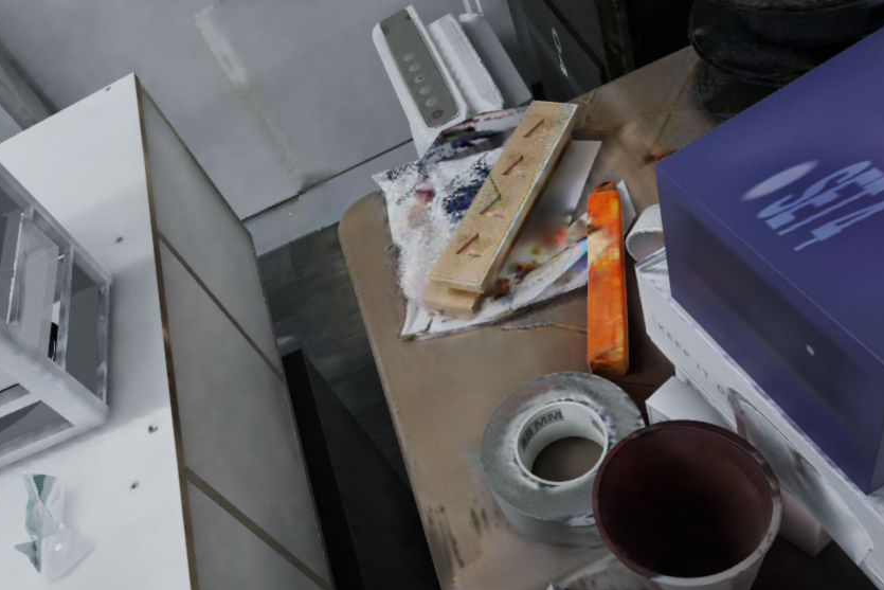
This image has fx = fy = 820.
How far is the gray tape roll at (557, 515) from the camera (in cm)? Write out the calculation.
Physical span ~ 12.1 cm
Opposite edges: (526, 535), (583, 372)
Span in the image = sqrt((583 - 526)**2 + (535 - 372)**2) = 173 px
Distance from the camera = focal length * physical span / span in the image = 820 * 12.1 / 173 = 57.4 cm
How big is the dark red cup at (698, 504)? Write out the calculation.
Physical span ~ 9.1 cm
Opposite edges: (633, 573), (754, 447)
Span in the image = sqrt((754 - 633)**2 + (573 - 447)**2) = 175 px
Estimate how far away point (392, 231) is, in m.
0.799
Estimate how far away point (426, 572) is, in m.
1.228
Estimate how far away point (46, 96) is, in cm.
170.8
